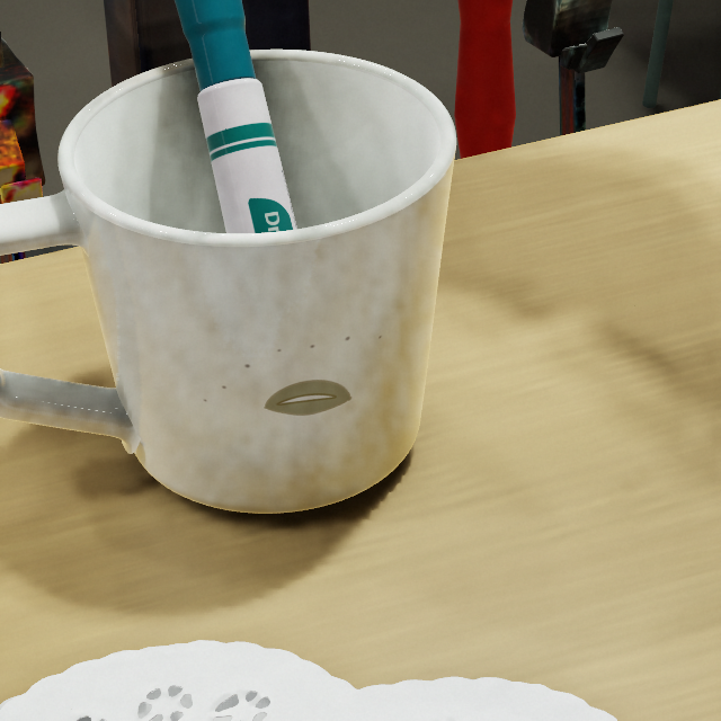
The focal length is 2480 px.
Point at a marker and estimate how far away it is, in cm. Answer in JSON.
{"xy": [238, 128], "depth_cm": 61.2}
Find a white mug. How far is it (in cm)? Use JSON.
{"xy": [203, 326], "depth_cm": 57.2}
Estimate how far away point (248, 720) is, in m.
0.545
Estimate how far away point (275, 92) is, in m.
0.635
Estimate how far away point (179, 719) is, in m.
0.546
